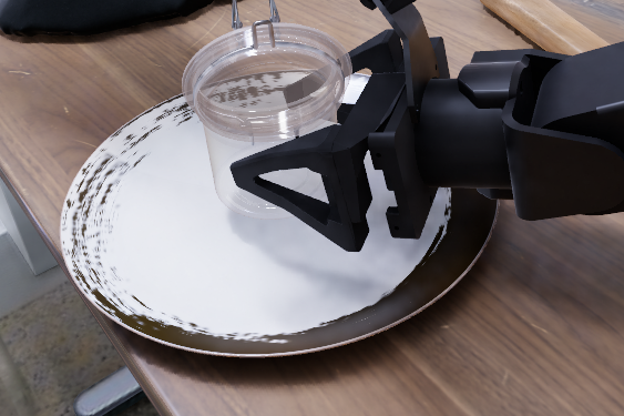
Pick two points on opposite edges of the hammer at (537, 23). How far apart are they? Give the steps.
Actual span ≈ 3.4 cm
Endpoints: (528, 37), (552, 3)
Apparent span = √((552 - 528)² + (37 - 3)²) = 42 px
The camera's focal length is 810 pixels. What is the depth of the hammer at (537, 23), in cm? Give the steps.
Distance from the camera = focal length × actual span / apparent span = 810 × 3.4 / 42 = 65.6 cm
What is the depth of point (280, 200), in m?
0.429
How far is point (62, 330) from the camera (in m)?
1.599
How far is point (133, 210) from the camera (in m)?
0.507
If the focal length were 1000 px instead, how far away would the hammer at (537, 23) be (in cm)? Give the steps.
Distance from the camera = focal length × actual span / apparent span = 1000 × 3.4 / 42 = 81.0 cm
